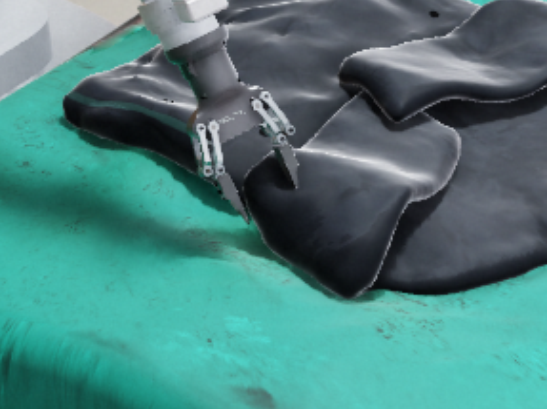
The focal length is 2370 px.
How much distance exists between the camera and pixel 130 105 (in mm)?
2640

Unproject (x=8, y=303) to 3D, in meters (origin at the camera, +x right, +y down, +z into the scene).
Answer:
(-0.268, 0.100, 2.413)

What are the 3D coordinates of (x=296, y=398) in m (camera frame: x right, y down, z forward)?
(0.022, 0.188, 2.291)

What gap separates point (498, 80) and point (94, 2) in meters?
1.354

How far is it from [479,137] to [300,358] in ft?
1.516

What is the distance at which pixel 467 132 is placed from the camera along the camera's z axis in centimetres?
268.8

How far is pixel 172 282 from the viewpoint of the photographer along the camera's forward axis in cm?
244.5

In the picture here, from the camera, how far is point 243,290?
7.971ft

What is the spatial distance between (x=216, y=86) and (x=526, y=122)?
44.8cm

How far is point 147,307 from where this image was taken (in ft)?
7.897

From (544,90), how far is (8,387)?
0.766 meters

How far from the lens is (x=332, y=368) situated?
232.4cm

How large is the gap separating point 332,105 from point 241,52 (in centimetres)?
15.0

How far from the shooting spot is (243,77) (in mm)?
2714

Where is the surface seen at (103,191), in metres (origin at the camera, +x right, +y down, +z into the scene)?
(-0.184, -0.014, 2.592)

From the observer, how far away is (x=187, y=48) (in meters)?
2.417

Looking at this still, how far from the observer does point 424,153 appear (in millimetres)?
2590
